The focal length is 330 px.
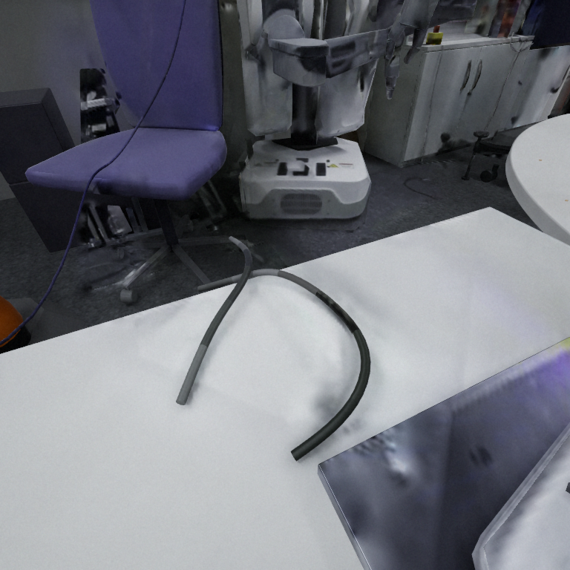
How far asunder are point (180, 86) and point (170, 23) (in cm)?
18.3

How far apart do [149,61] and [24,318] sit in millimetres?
1023

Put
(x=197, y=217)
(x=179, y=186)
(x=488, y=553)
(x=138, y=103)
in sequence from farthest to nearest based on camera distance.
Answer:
(x=197, y=217), (x=138, y=103), (x=179, y=186), (x=488, y=553)

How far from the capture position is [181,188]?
94.1 centimetres

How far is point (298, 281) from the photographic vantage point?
0.852ft

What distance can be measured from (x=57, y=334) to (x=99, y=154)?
65.0 centimetres

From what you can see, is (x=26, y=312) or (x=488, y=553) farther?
(x=26, y=312)

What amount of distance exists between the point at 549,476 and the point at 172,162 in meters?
1.13

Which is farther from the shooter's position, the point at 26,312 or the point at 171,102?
the point at 171,102

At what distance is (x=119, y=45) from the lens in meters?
1.19

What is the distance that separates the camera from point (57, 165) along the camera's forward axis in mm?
1071

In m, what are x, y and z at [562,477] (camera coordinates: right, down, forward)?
(0.114, 0.079, 0.135)

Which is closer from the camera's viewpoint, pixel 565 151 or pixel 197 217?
pixel 565 151

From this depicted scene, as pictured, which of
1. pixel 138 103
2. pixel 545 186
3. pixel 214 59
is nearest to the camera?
pixel 545 186

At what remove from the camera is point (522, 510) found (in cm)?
12.8

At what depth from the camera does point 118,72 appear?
48.93 inches

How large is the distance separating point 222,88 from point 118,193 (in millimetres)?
567

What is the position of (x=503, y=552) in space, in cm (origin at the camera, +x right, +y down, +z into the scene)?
(8.0, 9.8, 11.9)

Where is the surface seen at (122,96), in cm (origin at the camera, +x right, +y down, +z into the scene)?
(-64.2, -74.4, 129.1)

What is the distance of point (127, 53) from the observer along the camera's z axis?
1.20 m

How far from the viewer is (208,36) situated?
43.16 inches

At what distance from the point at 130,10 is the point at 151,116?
325 millimetres

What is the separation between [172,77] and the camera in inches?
47.47
